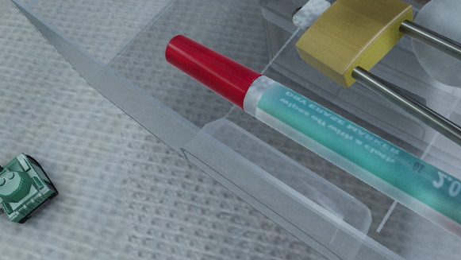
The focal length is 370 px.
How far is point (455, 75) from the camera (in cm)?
12.6
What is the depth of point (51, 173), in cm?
30.5
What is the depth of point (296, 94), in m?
0.134
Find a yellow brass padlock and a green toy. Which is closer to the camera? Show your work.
Yellow brass padlock: pixel (338, 38), depth ~ 12.8 cm
Green toy: pixel (22, 183), depth ~ 27.2 cm
Comparison: 12.8 < 27.2
Answer: yellow brass padlock
